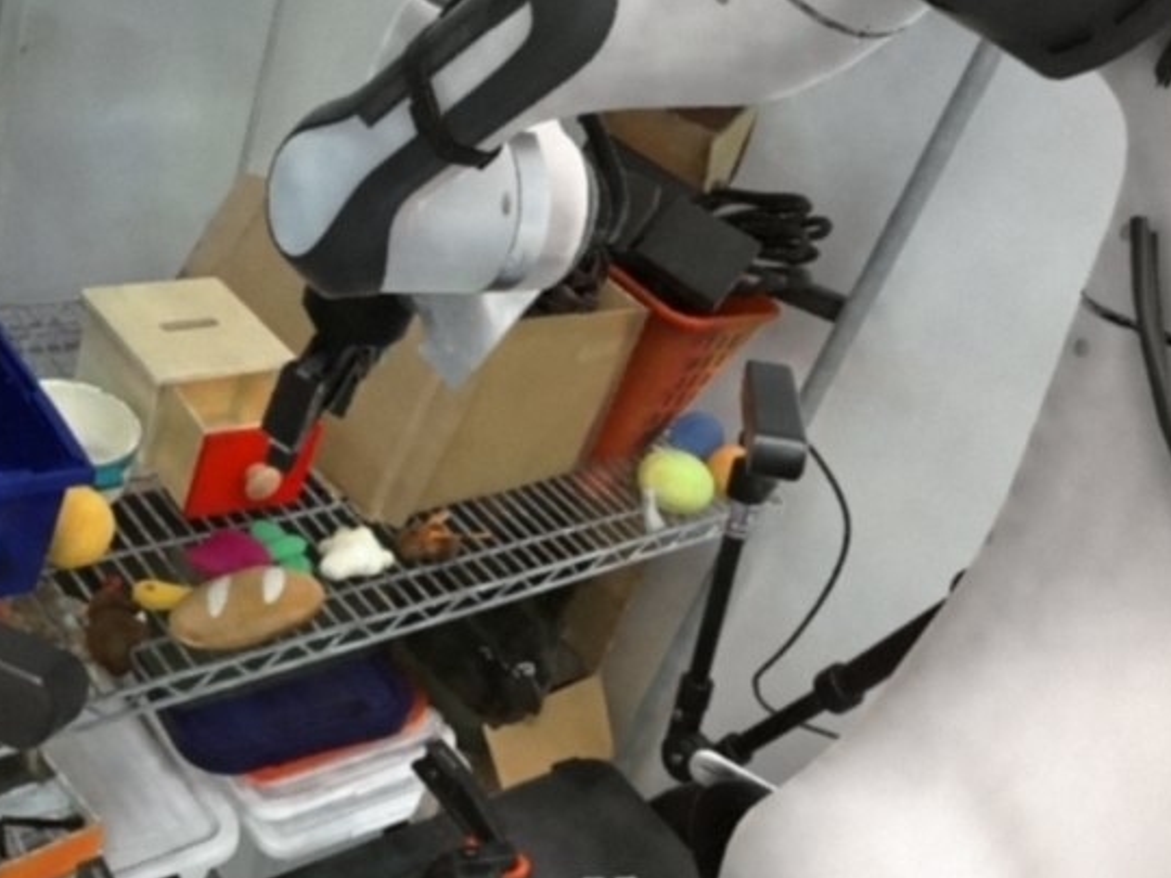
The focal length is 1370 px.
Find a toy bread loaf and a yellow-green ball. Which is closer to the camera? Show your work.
Toy bread loaf: at (230, 614), depth ≈ 104.7 cm
Yellow-green ball: at (679, 486), depth ≈ 139.6 cm
Compare the depths: 104.7 < 139.6
Answer: toy bread loaf
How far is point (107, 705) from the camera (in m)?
1.570
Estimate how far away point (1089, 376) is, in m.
0.395
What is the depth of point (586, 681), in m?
1.767
